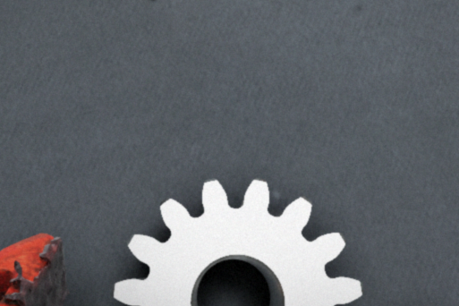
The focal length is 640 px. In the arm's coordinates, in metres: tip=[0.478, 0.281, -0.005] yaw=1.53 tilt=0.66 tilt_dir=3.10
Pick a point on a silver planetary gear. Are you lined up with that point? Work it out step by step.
Silver planetary gear: pixel (279, 249)
Going straight down, the gripper lands at: (257, 291)
Error right in the image ≈ 0.002 m
Error up in the image ≈ 0.007 m
Image right, in the arm's axes = (cos(yaw), sin(yaw)) = (cos(1.53), sin(1.53)) = (0.041, 0.999)
Image up, in the arm's axes = (-sin(yaw), cos(yaw)) = (-0.999, 0.041)
Move = error right × image right + error up × image up = 0.002 × (0.041, 0.999) + 0.007 × (-0.999, 0.041) = (-0.007, 0.002) m
Goal = tip + move = (0.478, 0.281) + (-0.007, 0.002) = (0.471, 0.283) m
Distance to move = √((-0.007)² + 0.002²) = 0.007 m
Lined up (within 0.02 m)? 0.007 < 0.02, so yes
